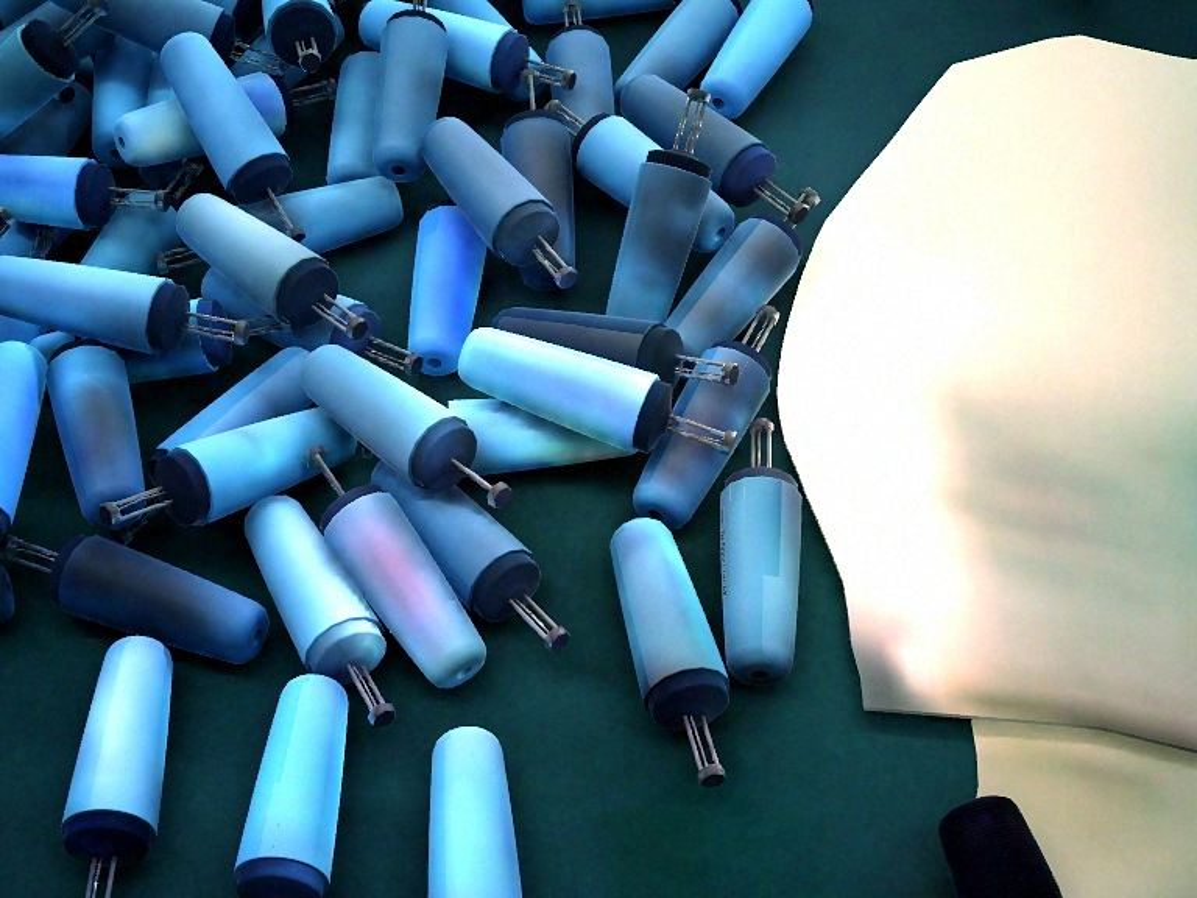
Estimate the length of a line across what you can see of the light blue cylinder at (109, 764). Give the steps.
True span ≈ 3.4 cm
Opposite edges: (78, 758), (163, 777)
Span in the image = √((163 - 78)² + (777 - 758)²) = 87 px
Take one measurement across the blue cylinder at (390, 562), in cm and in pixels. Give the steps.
True span ≈ 3.3 cm
Opposite edges: (357, 586), (421, 541)
Span in the image = √((421 - 357)² + (586 - 541)²) = 78 px
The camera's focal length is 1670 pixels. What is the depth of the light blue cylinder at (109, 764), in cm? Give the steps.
Distance = focal length × true span / span in the image = 1670 × 3.4 / 87 = 65.3 cm
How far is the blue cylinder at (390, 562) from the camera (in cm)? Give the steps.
Distance = focal length × true span / span in the image = 1670 × 3.3 / 78 = 70.7 cm
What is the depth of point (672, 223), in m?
0.788
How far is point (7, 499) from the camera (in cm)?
71.7
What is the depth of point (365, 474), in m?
0.777
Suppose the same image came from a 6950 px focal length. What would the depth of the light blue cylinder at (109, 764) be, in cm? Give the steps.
Distance = focal length × true span / span in the image = 6950 × 3.4 / 87 = 271.6 cm
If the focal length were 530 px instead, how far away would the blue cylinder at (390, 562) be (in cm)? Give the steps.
Distance = focal length × true span / span in the image = 530 × 3.3 / 78 = 22.4 cm
